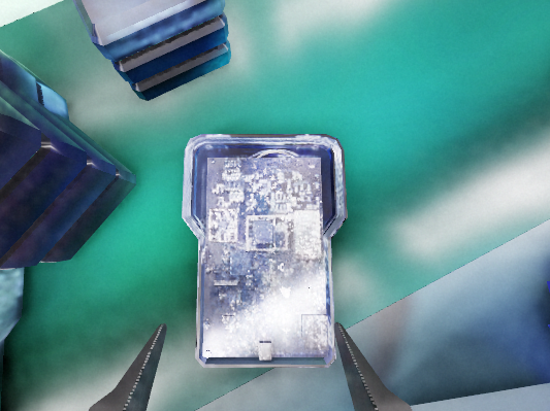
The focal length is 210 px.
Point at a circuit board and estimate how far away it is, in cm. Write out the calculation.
Pixel: (297, 198)
Edge pixels: (264, 133), (264, 367)
Size in the image = 367 - 133 = 234 px
Physical size ≈ 14.8 cm
Depth = focal length * physical size / size in the image = 210 * 14.8 / 234 = 13.3 cm
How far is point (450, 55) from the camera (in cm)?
17.2
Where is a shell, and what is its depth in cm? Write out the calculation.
Pixel: (151, 65)
Edge pixels: (118, 73), (227, 26)
Size in the image = sqrt((227 - 118)^2 + (73 - 26)^2) = 119 px
Physical size ≈ 7.8 cm
Depth = focal length * physical size / size in the image = 210 * 7.8 / 119 = 13.8 cm
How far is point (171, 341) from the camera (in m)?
0.148
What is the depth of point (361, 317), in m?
0.149
